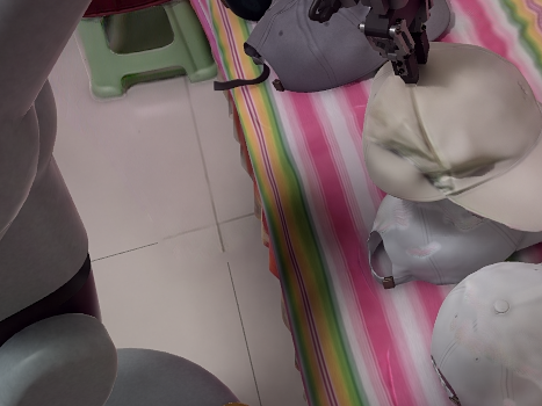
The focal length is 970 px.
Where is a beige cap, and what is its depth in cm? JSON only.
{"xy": [425, 145], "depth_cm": 97.7}
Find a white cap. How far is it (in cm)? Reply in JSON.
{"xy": [503, 377], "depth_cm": 97.5}
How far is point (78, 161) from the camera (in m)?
2.12
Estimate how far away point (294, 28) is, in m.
1.33
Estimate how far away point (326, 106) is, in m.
1.36
